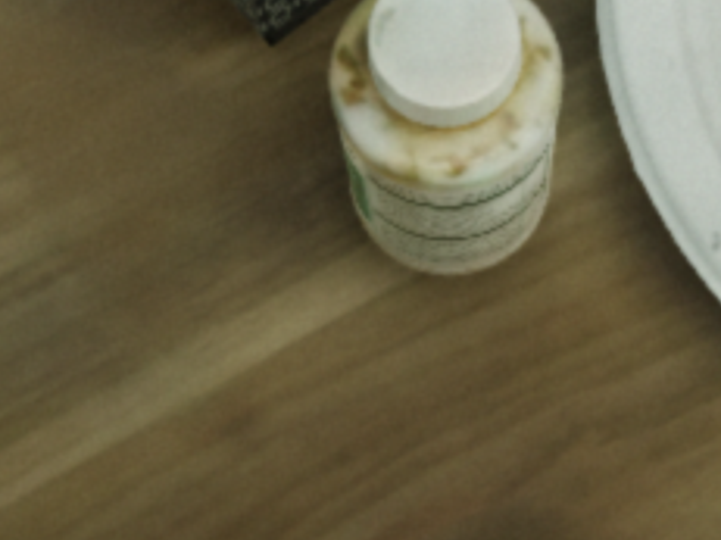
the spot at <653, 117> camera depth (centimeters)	48.5
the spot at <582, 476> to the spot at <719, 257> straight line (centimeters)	5.3
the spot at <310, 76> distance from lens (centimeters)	51.5
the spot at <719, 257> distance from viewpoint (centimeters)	47.7
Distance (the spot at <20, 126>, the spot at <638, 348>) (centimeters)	13.8
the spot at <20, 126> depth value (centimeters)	51.5
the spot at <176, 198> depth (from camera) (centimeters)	50.9
